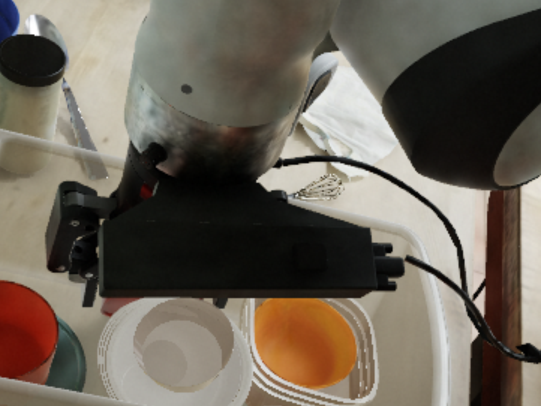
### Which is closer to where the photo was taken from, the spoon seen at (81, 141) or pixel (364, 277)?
pixel (364, 277)

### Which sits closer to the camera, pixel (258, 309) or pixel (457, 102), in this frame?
pixel (457, 102)

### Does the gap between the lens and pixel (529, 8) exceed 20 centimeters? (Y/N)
Y

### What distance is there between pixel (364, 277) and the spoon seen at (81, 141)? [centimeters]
36.4 centimeters

